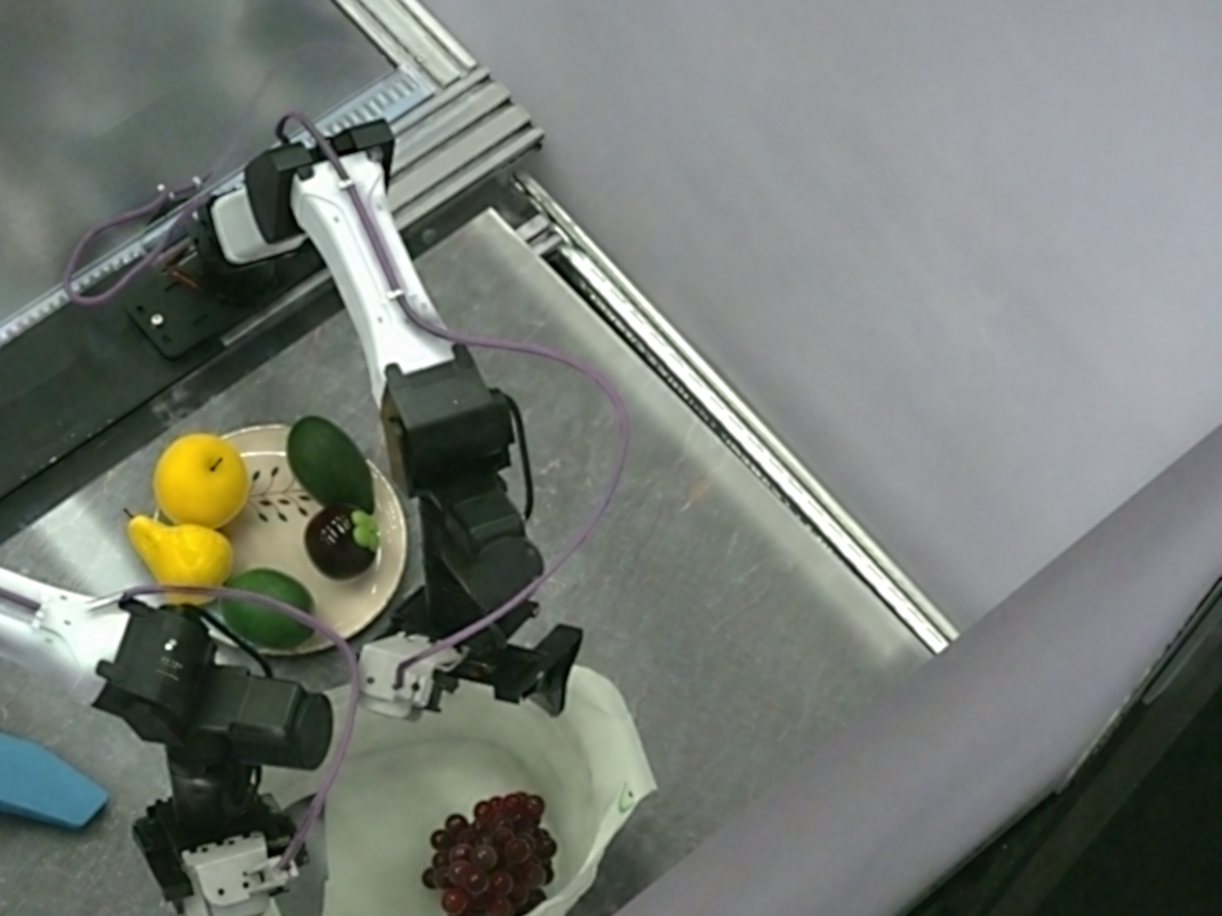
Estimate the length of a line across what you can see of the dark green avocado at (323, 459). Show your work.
Real span ≈ 9.9 cm
Opposite edges: (290, 427), (375, 511)
Apparent span = √((375 − 290)² + (511 − 427)²) = 120 px
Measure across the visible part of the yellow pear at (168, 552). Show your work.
Real span ≈ 8.3 cm
Opposite edges: (132, 544), (231, 568)
Apparent span = √((231 − 132)² + (568 − 544)²) = 102 px
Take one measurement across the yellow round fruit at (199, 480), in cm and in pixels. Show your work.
Real span ≈ 7.7 cm
Opposite edges: (155, 474), (249, 488)
Apparent span = √((249 − 155)² + (488 − 474)²) = 95 px
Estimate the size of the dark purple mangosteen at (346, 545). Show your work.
Real span ≈ 6.2 cm
Opposite edges: (315, 514), (369, 568)
Apparent span = √((369 − 315)² + (568 − 514)²) = 76 px
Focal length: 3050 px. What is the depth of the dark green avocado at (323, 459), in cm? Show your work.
Depth = focal length × real span / apparent span = 3050 × 9.9 / 120 = 251.6 cm
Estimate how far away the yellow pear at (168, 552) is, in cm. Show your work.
Depth = focal length × real span / apparent span = 3050 × 8.3 / 102 = 248.2 cm
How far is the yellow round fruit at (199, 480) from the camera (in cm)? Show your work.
Depth = focal length × real span / apparent span = 3050 × 7.7 / 95 = 247.2 cm
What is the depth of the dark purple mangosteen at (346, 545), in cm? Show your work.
Depth = focal length × real span / apparent span = 3050 × 6.2 / 76 = 248.8 cm
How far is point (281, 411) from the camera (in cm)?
260.3
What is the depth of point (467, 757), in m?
2.483
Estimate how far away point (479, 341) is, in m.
2.114
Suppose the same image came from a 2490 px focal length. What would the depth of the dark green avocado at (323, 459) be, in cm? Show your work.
Depth = focal length × real span / apparent span = 2490 × 9.9 / 120 = 205.4 cm
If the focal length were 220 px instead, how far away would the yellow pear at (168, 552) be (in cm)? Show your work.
Depth = focal length × real span / apparent span = 220 × 8.3 / 102 = 17.9 cm
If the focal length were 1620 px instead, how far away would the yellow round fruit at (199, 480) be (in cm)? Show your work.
Depth = focal length × real span / apparent span = 1620 × 7.7 / 95 = 131.3 cm
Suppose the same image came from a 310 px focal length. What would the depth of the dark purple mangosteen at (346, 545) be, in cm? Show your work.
Depth = focal length × real span / apparent span = 310 × 6.2 / 76 = 25.3 cm
